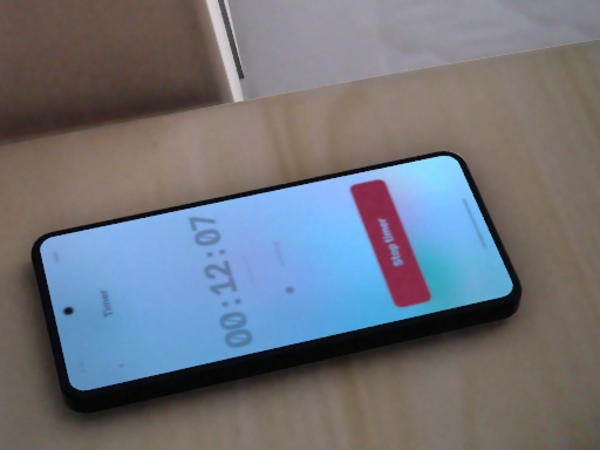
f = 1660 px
Is the point at (314, 19) nearer the camera than the black-framed smartphone @ (379, 249), or is it the reverse?

the black-framed smartphone @ (379, 249)

Does the point at (579, 314) sit beyond the 1200 mm mark from the camera? Return a boolean.

false

From the camera, how far is the point at (68, 206)?

around 613 mm

Estimate how far from the lens the point at (218, 220) is.

around 594 mm

